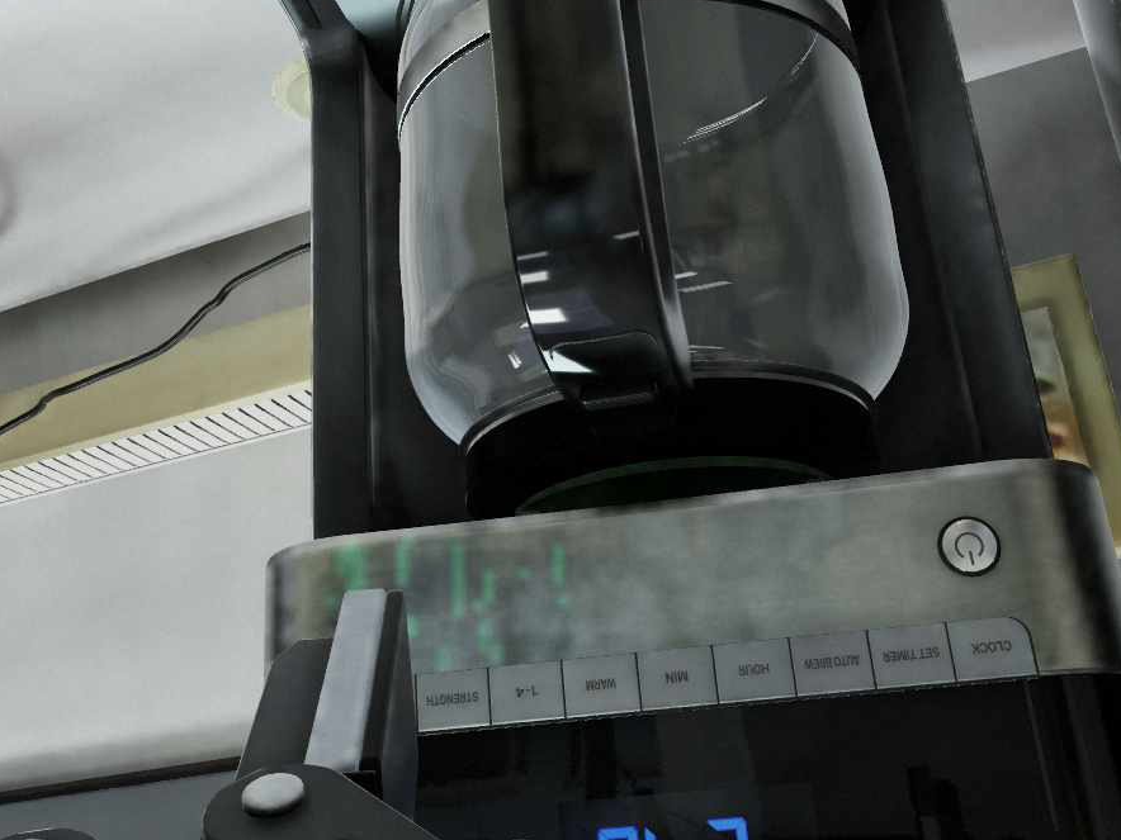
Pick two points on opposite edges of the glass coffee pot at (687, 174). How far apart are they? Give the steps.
Physical size ≈ 13.5 cm
Edge pixels: (400, 200), (876, 146)
Size in pixels = √((876 - 400)² + (200 - 146)²) = 479 px
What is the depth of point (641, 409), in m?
0.310
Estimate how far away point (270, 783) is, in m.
0.106
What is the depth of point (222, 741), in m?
0.828
